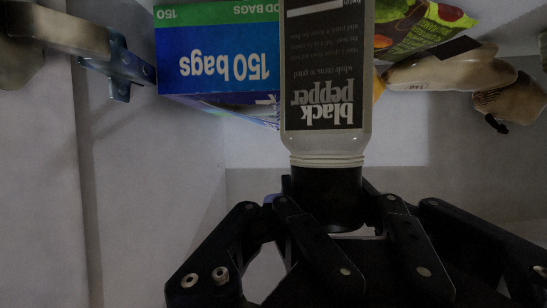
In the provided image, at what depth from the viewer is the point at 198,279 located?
70mm

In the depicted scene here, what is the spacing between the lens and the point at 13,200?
0.097 metres

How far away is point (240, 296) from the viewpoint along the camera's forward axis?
72mm

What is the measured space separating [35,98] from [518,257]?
214 mm

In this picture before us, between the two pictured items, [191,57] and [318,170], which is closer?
[318,170]

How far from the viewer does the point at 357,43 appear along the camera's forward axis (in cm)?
11.0

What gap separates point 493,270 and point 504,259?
0.020 meters

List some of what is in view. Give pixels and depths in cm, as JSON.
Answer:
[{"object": "spice grinder", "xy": [317, 93], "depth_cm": 11.8}]

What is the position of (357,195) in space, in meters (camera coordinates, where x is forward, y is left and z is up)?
(0.128, -0.050, -0.025)

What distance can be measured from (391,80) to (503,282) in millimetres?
296

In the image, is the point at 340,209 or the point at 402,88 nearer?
the point at 340,209

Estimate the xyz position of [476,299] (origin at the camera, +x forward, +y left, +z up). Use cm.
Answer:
(6.5, -6.1, -4.3)

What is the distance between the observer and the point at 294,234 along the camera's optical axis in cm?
8.8

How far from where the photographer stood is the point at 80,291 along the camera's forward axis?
0.414 feet

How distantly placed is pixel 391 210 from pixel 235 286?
8.0 centimetres

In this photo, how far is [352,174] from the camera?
0.126m

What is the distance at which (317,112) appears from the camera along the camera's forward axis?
0.119m

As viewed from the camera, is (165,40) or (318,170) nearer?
(318,170)
